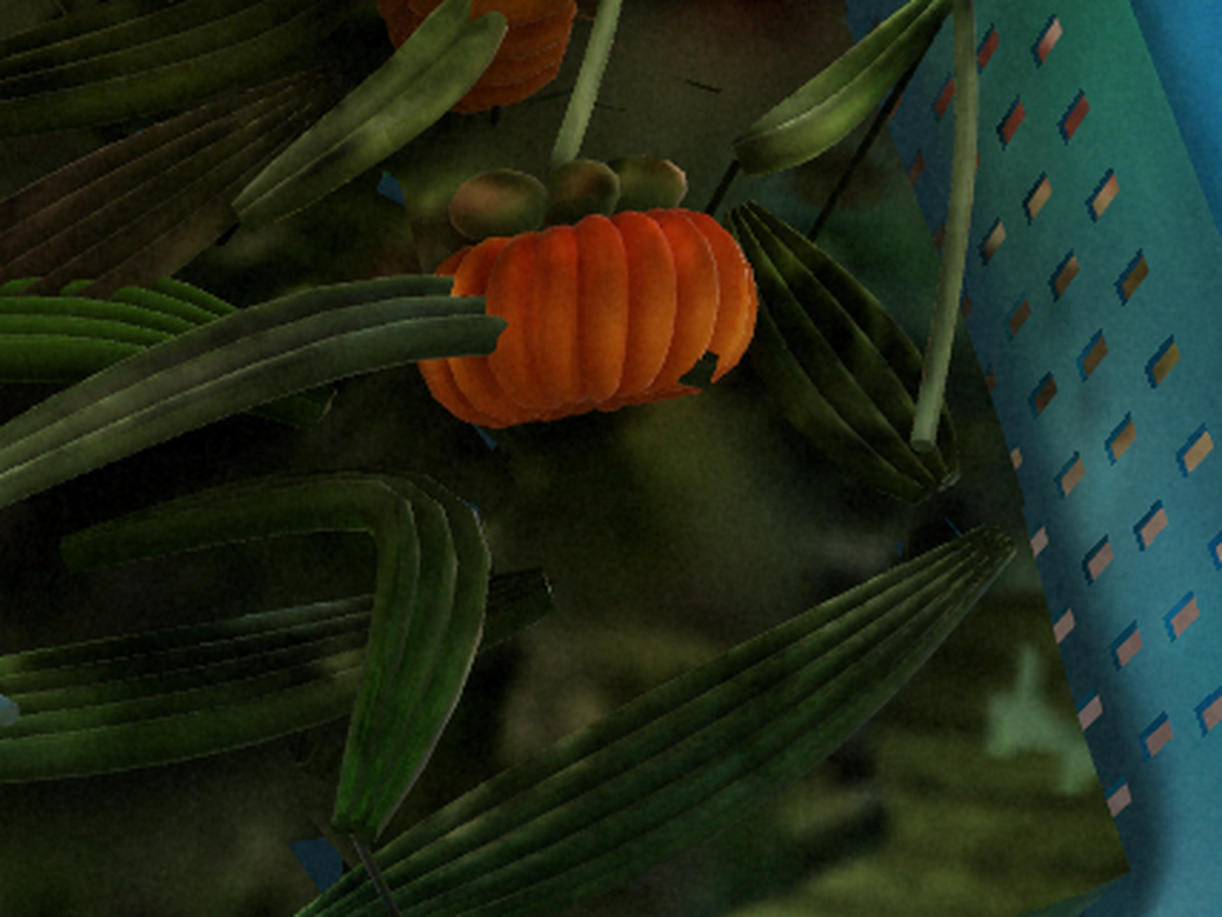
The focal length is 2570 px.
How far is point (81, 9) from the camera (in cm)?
27.9
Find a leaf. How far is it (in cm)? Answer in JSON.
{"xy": [623, 781], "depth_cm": 24.6}
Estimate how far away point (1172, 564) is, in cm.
25.5
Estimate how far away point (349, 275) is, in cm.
28.0
